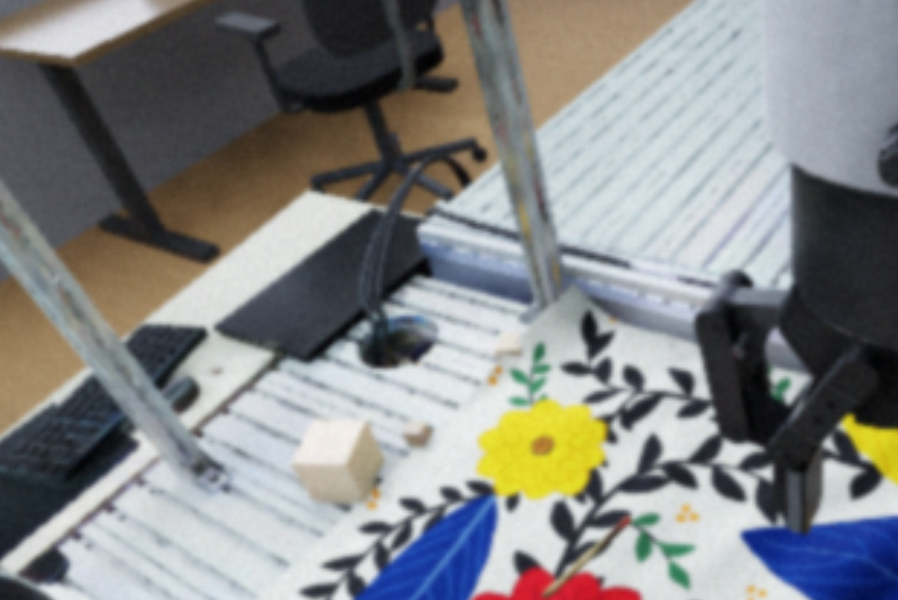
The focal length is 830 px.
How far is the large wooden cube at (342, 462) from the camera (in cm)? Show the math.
True size ≈ 9.3 cm
Edge pixels: (290, 462), (384, 462)
Size in the image = 384 - 290 = 94 px
Depth = focal length · true size / size in the image = 830 · 9.3 / 94 = 82.1 cm
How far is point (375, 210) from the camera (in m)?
1.213
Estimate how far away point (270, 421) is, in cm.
93.4
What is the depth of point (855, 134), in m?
0.174
